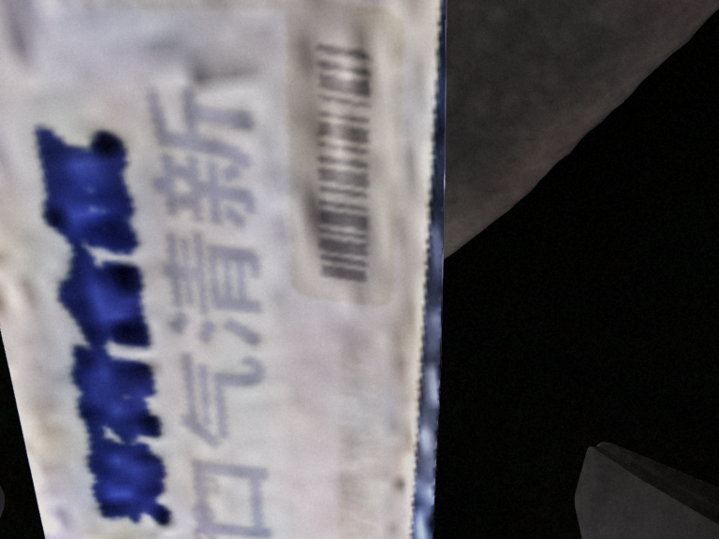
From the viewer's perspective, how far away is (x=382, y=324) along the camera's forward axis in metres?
0.11

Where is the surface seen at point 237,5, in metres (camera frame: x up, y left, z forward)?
(0.028, 0.013, 0.091)

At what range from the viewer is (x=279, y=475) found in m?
0.12

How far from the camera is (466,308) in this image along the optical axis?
258 millimetres

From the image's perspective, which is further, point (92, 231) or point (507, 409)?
point (507, 409)

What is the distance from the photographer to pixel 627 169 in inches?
8.91

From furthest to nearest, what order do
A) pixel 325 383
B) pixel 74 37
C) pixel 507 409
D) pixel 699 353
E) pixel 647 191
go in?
pixel 507 409 → pixel 699 353 → pixel 647 191 → pixel 325 383 → pixel 74 37

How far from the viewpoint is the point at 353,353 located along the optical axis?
11.1 centimetres

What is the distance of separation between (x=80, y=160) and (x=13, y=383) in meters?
0.03

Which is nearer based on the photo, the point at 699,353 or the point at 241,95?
the point at 241,95

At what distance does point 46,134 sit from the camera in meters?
0.10

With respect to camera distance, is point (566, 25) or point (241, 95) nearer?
point (241, 95)

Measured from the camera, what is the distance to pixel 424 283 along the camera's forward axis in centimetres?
10.7

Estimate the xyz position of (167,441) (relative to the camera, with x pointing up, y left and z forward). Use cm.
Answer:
(-2.3, 2.6, 11.7)

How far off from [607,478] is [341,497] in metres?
0.04

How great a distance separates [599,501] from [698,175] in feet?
0.48

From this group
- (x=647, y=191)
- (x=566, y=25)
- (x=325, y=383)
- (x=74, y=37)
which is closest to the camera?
(x=74, y=37)

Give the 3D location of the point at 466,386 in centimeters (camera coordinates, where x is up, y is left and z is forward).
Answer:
(-3.7, -3.4, 27.2)

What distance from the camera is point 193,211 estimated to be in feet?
0.33

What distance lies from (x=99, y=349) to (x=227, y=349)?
0.02m

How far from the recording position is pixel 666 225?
0.760 feet

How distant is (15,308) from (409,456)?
0.180ft

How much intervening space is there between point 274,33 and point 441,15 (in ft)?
0.06
